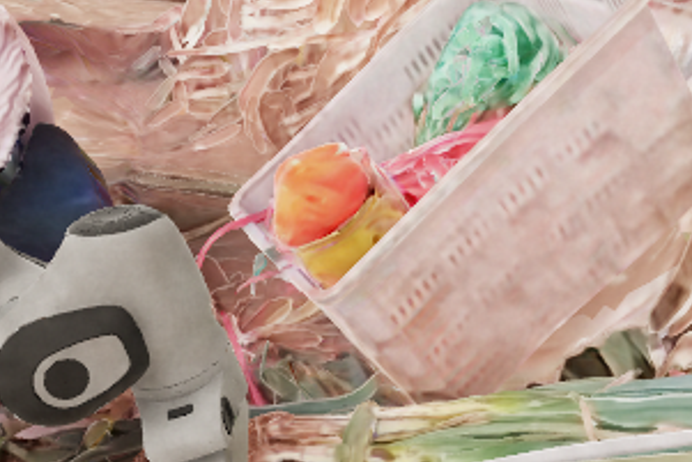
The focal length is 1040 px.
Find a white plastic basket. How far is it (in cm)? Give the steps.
Position in the image: (449, 256)
Edges: (336, 326), (652, 13)
Size in pixels = √((652 − 336)² + (326 − 13)²) = 445 px
True size ≈ 50.2 cm
Depth = focal length × true size ÷ size in pixels = 1040 × 50.2 ÷ 445 = 117.3 cm
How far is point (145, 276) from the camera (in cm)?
76.0
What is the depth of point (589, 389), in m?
1.199
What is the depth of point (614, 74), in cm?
118.9
